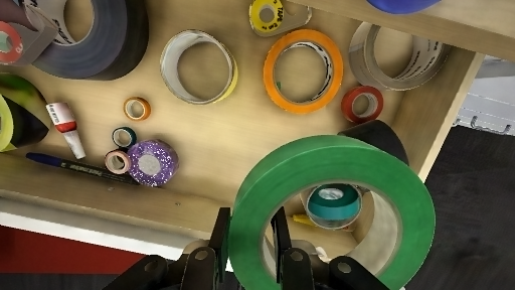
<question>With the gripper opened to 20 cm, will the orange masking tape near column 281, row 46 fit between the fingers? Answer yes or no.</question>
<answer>yes</answer>
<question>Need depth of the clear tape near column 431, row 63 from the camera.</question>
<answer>approx. 24.8 cm</answer>
